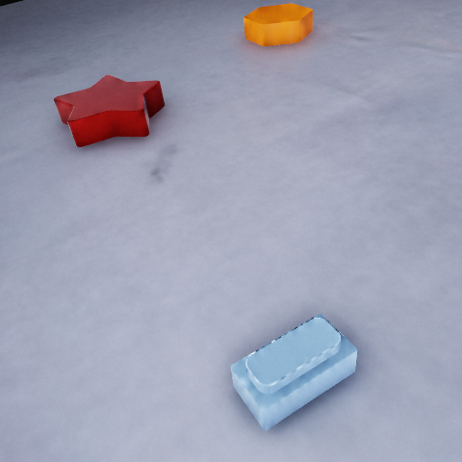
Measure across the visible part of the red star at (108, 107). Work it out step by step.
Physical size ≈ 6.2 cm
Opposite edges: (59, 116), (163, 99)
Size in the image = √((163 - 59)² + (116 - 99)²) = 105 px
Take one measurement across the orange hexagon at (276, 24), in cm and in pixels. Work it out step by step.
Physical size ≈ 5.2 cm
Opposite edges: (244, 28), (312, 21)
Size in the image = √((312 - 244)² + (28 - 21)²) = 68 px
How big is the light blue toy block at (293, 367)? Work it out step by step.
Physical size ≈ 3.2 cm
Opposite edges: (243, 401), (343, 335)
Size in the image = √((343 - 243)² + (401 - 335)²) = 120 px
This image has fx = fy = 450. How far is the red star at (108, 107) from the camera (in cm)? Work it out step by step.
Depth = focal length × physical size / size in the image = 450 × 6.2 / 105 = 26.6 cm
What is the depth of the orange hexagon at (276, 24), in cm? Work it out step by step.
Depth = focal length × physical size / size in the image = 450 × 5.2 / 68 = 34.4 cm
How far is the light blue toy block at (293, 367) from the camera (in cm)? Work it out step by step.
Depth = focal length × physical size / size in the image = 450 × 3.2 / 120 = 12.0 cm
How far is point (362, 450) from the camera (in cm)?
11.3
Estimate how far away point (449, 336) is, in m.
0.135
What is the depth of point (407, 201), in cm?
18.4
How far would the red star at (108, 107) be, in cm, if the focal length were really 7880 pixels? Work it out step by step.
Depth = focal length × physical size / size in the image = 7880 × 6.2 / 105 = 465.3 cm
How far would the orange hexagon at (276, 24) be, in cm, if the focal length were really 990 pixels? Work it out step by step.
Depth = focal length × physical size / size in the image = 990 × 5.2 / 68 = 75.7 cm
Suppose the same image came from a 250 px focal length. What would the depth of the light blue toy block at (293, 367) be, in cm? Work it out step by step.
Depth = focal length × physical size / size in the image = 250 × 3.2 / 120 = 6.7 cm
